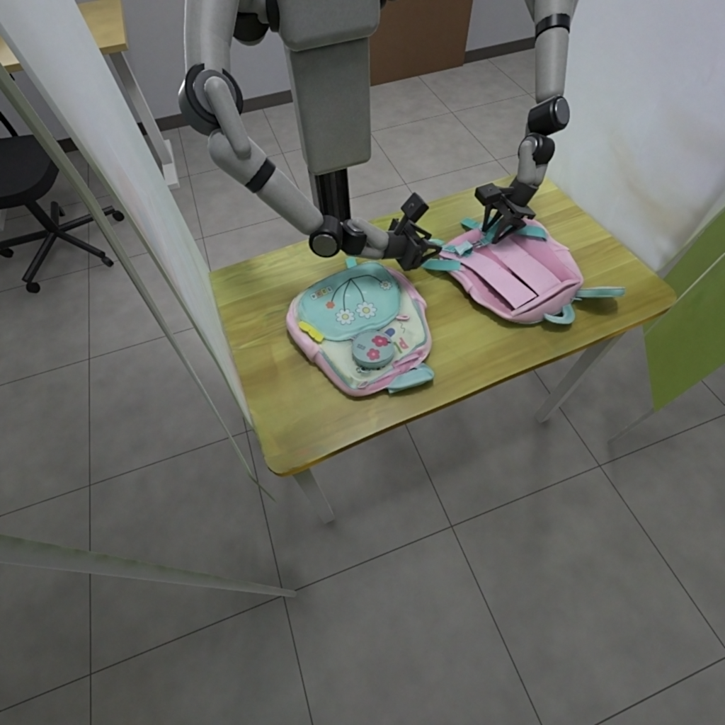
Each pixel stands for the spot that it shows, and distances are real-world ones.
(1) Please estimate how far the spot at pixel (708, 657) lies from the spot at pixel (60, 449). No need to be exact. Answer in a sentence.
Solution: It comes to 2.3 meters.
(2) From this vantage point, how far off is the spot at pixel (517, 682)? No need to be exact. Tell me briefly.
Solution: Looks like 1.2 meters.
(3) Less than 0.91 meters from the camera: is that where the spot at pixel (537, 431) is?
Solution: no
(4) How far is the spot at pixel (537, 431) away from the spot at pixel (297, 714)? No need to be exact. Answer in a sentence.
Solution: It comes to 1.2 meters.
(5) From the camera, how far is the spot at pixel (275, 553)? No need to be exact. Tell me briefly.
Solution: 1.4 meters from the camera.
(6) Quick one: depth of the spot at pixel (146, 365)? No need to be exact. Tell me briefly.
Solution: Estimated at 1.8 meters.
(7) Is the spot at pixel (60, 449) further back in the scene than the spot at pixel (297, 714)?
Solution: yes
